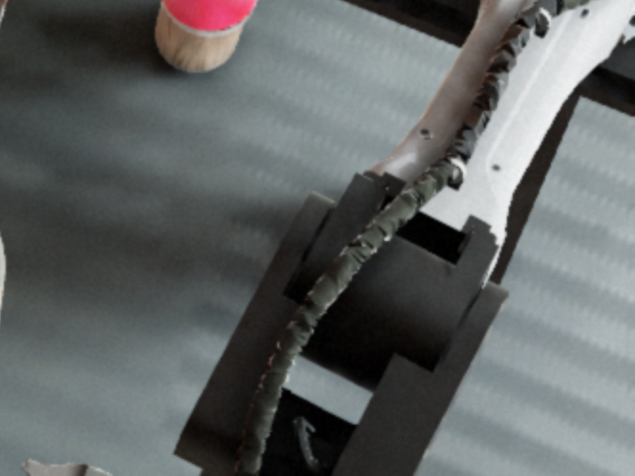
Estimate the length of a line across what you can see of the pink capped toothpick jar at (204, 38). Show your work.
True span ~ 4.3 cm
Endpoints: (155, 35), (236, 41)
Apparent span = sqrt((236 - 155)**2 + (41 - 35)**2) = 81 px
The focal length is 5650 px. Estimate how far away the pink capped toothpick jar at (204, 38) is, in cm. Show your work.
Depth = focal length * true span / apparent span = 5650 * 4.3 / 81 = 299.9 cm
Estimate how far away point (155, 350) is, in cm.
285.7
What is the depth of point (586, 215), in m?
2.899
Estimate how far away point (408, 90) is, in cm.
292.2
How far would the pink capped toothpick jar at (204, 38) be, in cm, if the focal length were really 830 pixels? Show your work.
Depth = focal length * true span / apparent span = 830 * 4.3 / 81 = 44.1 cm
